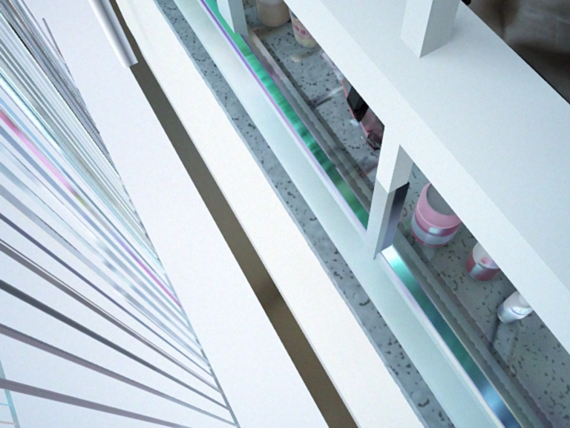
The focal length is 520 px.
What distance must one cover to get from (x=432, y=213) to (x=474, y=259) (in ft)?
0.311

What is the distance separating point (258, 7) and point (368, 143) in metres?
0.344

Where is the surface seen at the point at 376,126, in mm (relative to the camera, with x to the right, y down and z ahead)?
(154, -146, 864)

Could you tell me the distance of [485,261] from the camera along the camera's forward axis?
68.5 cm

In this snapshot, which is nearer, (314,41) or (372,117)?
(372,117)

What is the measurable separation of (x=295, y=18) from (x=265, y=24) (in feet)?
0.343

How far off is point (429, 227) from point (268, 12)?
0.516 m

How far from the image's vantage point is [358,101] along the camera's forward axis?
2.546 ft

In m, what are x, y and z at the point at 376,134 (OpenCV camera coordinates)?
(0.152, -0.131, 0.855)

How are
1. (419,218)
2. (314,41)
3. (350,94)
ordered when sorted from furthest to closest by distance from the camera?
(314,41) > (350,94) > (419,218)

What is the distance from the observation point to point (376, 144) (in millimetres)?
838

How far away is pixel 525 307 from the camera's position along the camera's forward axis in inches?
25.92

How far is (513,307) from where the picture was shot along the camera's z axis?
66.6 cm

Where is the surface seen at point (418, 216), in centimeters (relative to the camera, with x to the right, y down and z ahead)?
(18.7, 0.4, 72.1)

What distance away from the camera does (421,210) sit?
70.4cm

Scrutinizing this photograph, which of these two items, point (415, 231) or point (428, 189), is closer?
point (428, 189)

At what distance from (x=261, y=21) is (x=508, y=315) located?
68.2 centimetres

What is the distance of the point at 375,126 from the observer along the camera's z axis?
86.3 centimetres

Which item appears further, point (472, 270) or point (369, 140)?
point (369, 140)

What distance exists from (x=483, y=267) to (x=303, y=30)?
0.514m

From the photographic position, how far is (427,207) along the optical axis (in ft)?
2.259

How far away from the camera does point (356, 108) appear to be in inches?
31.14

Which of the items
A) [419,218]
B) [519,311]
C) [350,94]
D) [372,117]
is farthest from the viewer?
[372,117]
